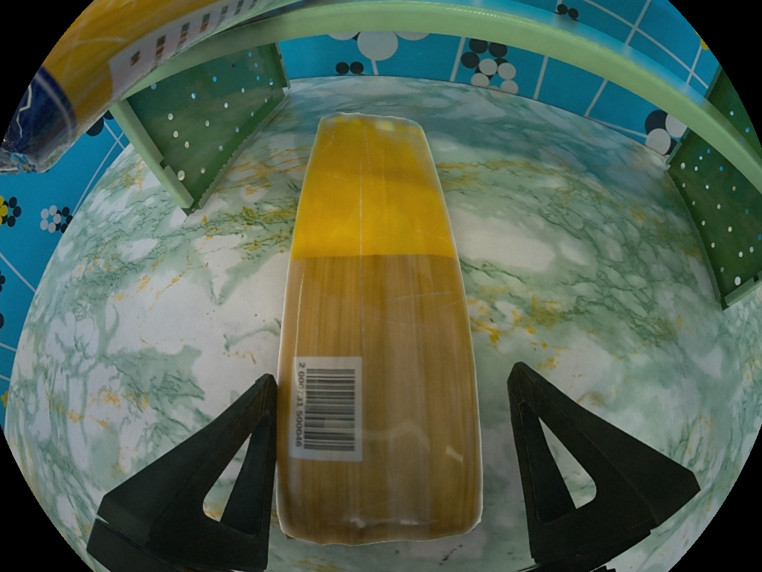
fingertip-to-spot at pixel [225, 368] lateral offset - Left 9.0 cm.
the spot at pixel [216, 67] offset left or right of the jaws - Left 14.6 cm.
the spot at pixel [216, 67] z distance from camera - 15.8 cm.
side shift to align with the spot at pixel [396, 296] - Right 0.1 cm.
the spot at pixel [396, 296] ahead of fingertips along the approach axis - 2.8 cm.
